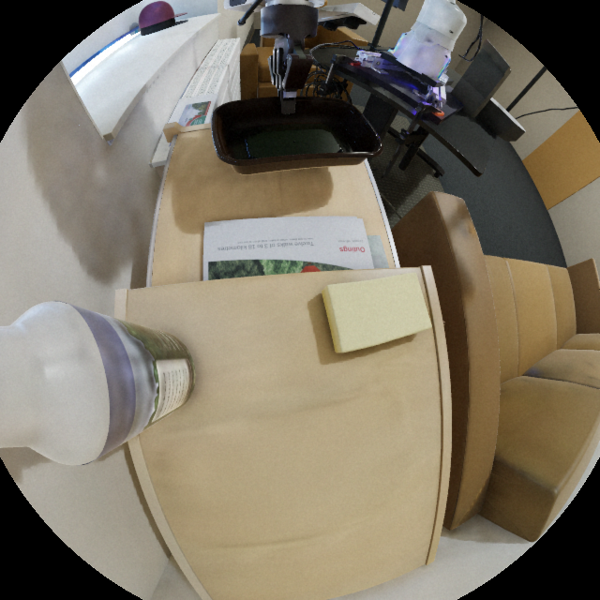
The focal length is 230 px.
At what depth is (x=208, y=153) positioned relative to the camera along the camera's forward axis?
307mm

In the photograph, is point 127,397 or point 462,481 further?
point 462,481

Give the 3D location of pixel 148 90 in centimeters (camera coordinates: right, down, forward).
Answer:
(-33.8, -46.7, 28.8)

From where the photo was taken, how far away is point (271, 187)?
0.31 m

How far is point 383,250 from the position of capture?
12.27 inches

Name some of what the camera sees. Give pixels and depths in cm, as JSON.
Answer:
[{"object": "yellow sponge", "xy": [365, 309], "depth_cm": 22.4}, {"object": "leaflet", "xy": [381, 262], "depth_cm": 30.7}, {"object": "spray bottle", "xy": [94, 401], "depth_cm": 6.2}, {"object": "black tray", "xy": [261, 123], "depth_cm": 27.9}]

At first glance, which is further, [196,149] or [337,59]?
[337,59]

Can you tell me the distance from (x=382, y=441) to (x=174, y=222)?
0.38 meters

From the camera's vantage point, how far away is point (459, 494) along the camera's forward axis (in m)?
0.25

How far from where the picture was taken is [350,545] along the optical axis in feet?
0.58

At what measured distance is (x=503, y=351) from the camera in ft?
1.99

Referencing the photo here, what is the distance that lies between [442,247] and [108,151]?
0.61m

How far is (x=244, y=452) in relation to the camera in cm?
19.7

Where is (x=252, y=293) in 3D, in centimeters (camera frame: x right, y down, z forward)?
(-4.8, -0.6, 23.5)

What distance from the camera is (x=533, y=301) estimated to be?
2.259 ft

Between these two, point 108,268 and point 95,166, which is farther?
point 108,268

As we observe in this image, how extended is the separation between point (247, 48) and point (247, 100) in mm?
1300

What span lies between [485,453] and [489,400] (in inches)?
4.33
